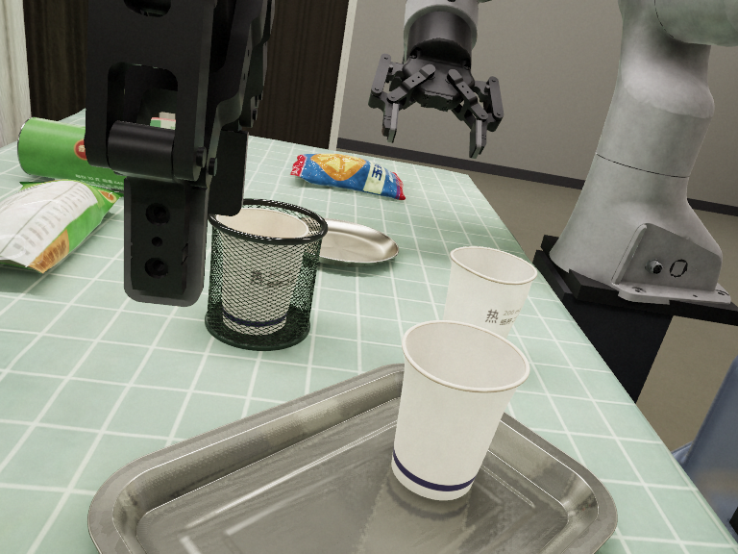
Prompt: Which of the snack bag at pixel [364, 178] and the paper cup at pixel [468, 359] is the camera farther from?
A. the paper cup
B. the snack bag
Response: B.

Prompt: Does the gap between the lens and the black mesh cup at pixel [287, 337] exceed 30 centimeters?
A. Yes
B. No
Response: A.

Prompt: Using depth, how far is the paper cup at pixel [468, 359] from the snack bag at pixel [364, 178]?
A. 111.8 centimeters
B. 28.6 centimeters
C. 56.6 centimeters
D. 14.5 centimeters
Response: C.

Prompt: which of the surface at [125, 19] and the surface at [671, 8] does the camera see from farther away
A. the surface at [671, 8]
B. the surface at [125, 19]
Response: A.

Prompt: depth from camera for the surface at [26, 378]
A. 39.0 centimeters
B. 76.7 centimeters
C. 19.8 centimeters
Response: A.

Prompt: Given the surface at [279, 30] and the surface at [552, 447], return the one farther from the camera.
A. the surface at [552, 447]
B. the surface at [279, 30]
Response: B.

